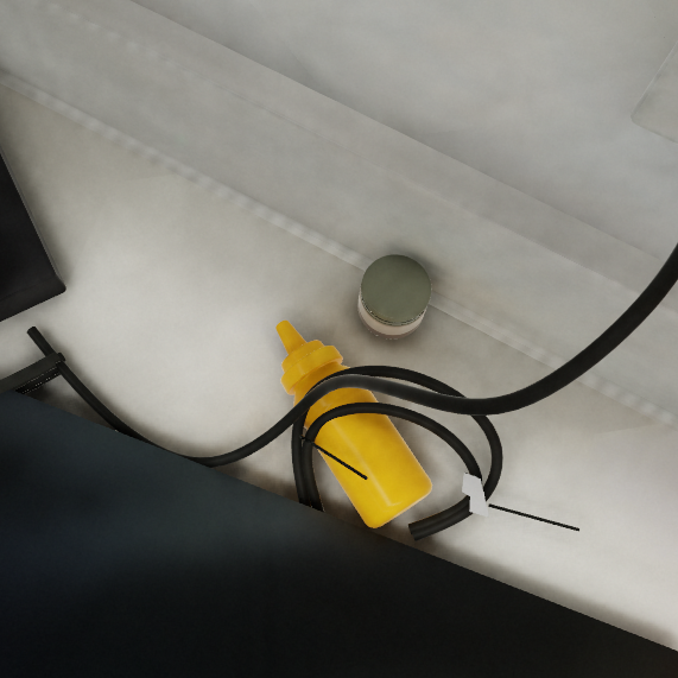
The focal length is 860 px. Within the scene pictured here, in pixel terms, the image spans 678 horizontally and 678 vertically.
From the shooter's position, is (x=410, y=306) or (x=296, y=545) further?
(x=410, y=306)

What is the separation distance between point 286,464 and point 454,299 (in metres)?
0.122

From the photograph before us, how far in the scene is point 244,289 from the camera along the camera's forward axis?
17.97 inches

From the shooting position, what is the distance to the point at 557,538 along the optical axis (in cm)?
42.3

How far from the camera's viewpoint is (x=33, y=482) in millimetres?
386

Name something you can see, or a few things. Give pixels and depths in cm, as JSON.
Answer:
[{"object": "toy spice jar", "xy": [384, 284], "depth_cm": 42.5}]

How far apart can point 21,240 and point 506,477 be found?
0.891 ft

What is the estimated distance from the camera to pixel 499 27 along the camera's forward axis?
0.289m

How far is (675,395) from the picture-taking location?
420 millimetres

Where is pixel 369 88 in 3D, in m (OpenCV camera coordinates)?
(0.013, -0.103, 0.357)

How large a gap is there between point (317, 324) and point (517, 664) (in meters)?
0.190

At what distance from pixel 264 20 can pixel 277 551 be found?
0.228 meters

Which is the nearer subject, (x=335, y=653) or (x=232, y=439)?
(x=335, y=653)

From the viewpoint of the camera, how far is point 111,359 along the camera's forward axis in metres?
0.442

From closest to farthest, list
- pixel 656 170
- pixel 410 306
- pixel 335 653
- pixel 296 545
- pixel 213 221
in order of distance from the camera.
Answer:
1. pixel 656 170
2. pixel 335 653
3. pixel 296 545
4. pixel 410 306
5. pixel 213 221

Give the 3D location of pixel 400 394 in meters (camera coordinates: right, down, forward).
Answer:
(0.022, 0.019, 0.300)

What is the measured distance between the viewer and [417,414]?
39.4cm

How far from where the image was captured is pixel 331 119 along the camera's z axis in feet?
1.232
